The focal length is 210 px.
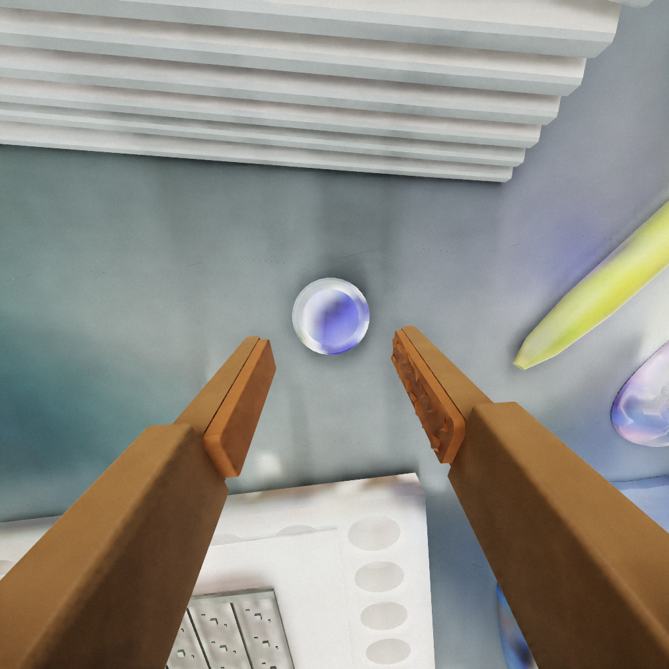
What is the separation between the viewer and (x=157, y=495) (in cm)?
2.6

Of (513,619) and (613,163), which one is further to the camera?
(513,619)

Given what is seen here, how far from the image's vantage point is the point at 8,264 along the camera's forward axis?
3.57 inches

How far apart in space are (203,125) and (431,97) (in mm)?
72

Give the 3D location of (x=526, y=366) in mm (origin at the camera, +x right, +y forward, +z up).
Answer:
(84, 91, -14)

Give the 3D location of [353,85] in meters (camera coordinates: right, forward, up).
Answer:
(0.005, 0.057, 0.068)

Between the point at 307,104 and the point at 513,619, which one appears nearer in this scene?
the point at 307,104

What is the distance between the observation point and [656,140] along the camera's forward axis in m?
0.08

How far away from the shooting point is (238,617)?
0.11 metres

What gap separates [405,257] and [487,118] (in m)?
0.04

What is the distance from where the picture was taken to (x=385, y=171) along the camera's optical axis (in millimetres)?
81

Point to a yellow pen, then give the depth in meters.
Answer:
(589, 304), 0.083 meters

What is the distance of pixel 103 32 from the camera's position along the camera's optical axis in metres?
0.05

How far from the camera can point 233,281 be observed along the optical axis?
9.3 cm

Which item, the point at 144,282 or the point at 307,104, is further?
the point at 144,282

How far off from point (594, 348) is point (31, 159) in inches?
10.21

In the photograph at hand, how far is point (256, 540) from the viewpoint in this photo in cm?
10.3

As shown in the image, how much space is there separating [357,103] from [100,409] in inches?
6.59
